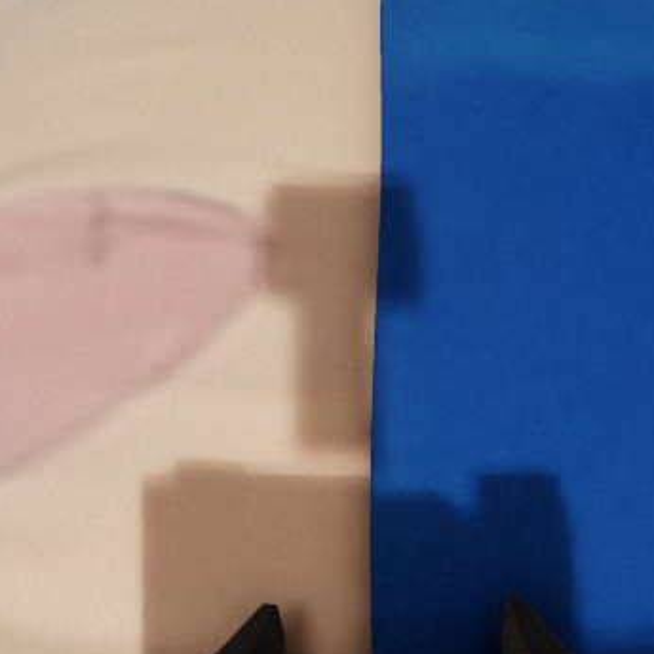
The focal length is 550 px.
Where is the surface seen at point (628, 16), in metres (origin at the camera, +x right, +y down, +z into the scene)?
(0.125, -0.131, 0.182)

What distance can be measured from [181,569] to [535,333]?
0.111 meters

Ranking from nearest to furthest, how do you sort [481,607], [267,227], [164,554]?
[481,607] < [164,554] < [267,227]

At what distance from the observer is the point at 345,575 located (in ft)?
0.418

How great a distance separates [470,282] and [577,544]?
7.4cm

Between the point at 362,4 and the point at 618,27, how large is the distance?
113mm

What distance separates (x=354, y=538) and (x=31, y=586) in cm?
9.5

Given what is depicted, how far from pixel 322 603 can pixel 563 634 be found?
0.058 meters

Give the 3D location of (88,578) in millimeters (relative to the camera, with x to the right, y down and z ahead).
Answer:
(-67, 70, 133)

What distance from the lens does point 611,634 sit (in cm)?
10.5

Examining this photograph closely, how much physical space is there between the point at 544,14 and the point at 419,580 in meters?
0.209

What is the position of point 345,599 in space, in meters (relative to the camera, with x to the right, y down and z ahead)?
(0.003, 0.067, 0.125)

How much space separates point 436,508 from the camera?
12.4 centimetres

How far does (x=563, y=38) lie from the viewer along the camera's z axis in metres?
0.179

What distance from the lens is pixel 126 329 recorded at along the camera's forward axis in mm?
163

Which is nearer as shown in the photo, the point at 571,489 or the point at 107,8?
the point at 571,489

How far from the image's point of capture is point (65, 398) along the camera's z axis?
0.513 feet

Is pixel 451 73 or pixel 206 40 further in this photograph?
pixel 206 40

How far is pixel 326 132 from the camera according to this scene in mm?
185

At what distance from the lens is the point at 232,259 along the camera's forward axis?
16.9 cm

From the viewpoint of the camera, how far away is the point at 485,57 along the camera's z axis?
0.178 meters

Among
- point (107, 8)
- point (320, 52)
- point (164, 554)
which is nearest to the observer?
point (164, 554)

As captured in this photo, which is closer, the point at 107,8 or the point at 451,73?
the point at 451,73
